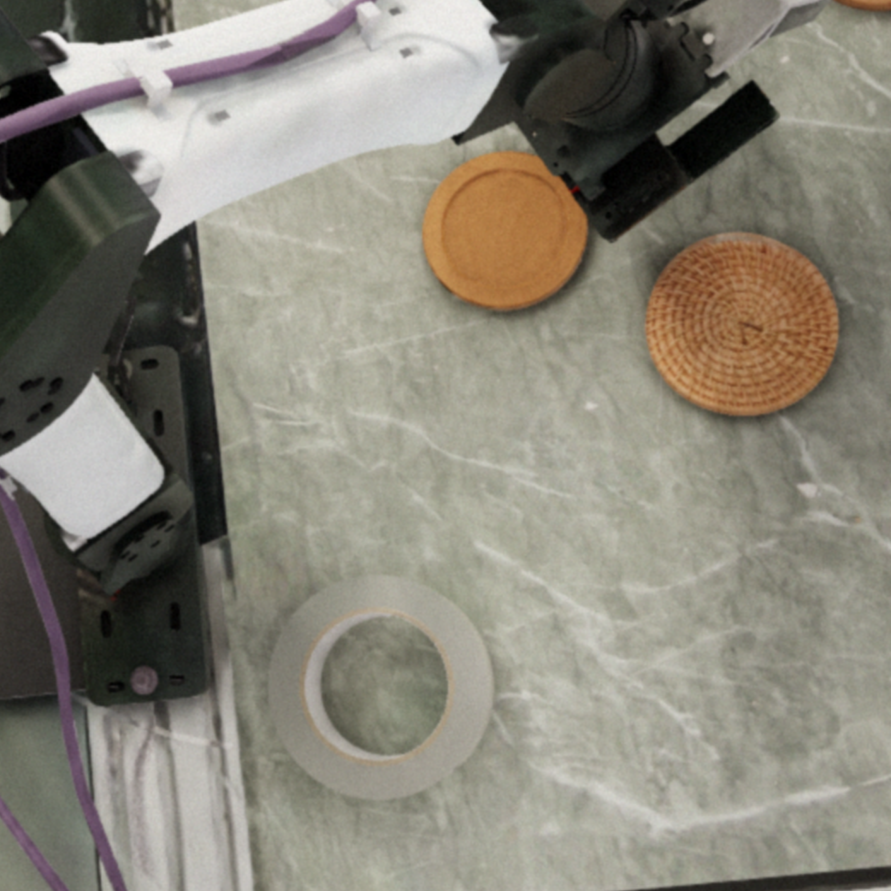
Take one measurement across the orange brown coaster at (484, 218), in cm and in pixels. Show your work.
Physical span ≈ 9.2 cm
Opposite edges: (446, 176), (559, 288)
Apparent span = √((559 - 446)² + (288 - 176)²) = 159 px
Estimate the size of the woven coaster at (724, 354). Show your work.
Physical span ≈ 10.2 cm
Opposite edges: (644, 324), (837, 324)
Apparent span = 837 - 644 = 193 px
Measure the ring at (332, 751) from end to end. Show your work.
Physical span ≈ 11.7 cm
Opposite edges: (299, 607), (459, 767)
Apparent span = √((459 - 299)² + (767 - 607)²) = 226 px
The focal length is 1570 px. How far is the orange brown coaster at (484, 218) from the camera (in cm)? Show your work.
Depth = focal length · physical span / apparent span = 1570 · 9.2 / 159 = 90.8 cm
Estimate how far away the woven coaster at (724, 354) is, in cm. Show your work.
Depth = focal length · physical span / apparent span = 1570 · 10.2 / 193 = 83.0 cm
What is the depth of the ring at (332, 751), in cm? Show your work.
Depth = focal length · physical span / apparent span = 1570 · 11.7 / 226 = 81.3 cm
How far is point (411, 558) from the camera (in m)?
0.87
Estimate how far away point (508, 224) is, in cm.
88.8
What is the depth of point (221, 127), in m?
0.50
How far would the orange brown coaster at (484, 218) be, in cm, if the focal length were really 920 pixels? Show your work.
Depth = focal length · physical span / apparent span = 920 · 9.2 / 159 = 53.2 cm
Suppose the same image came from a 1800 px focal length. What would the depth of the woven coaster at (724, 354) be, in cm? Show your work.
Depth = focal length · physical span / apparent span = 1800 · 10.2 / 193 = 95.1 cm
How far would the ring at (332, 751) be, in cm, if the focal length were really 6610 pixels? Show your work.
Depth = focal length · physical span / apparent span = 6610 · 11.7 / 226 = 342.2 cm
